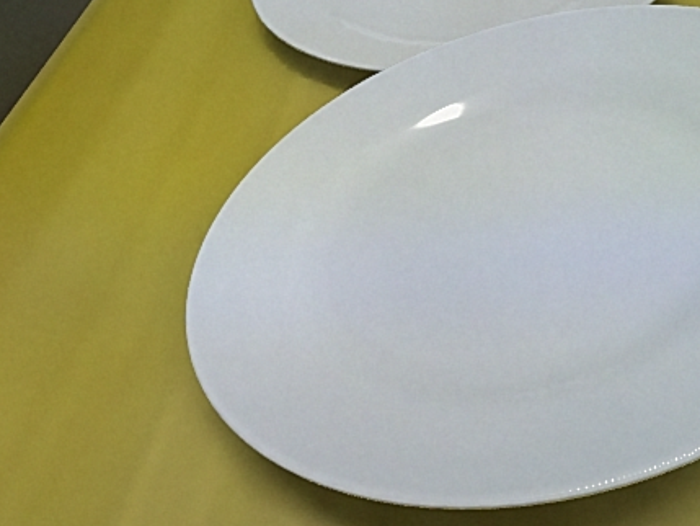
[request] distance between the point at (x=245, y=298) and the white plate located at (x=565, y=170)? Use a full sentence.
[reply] A straight line from the point at (x=245, y=298) to the white plate located at (x=565, y=170) would be 7.5 cm long.
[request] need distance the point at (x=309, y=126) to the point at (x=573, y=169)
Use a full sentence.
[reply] The distance separating the point at (x=309, y=126) and the point at (x=573, y=169) is roughly 7.3 cm.
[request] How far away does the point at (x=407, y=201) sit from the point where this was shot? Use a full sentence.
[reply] The distance from the camera to the point at (x=407, y=201) is 19.4 cm.
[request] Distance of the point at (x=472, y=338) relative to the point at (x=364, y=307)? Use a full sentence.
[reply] As the crow flies, the point at (x=364, y=307) to the point at (x=472, y=338) is 2.7 cm.
